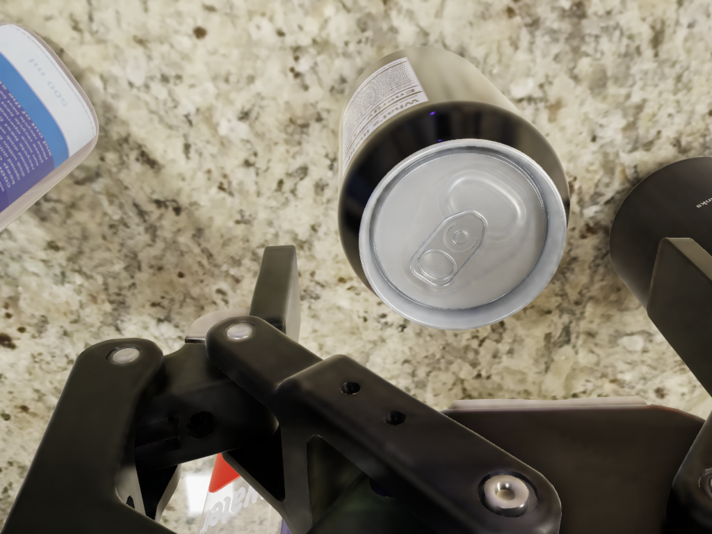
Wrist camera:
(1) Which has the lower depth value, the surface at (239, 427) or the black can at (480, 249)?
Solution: The surface at (239, 427) is nearer the lens.
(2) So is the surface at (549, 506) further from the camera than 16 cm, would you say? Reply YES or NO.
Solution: NO
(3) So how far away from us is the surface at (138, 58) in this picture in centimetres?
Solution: About 26.9 cm from the camera.
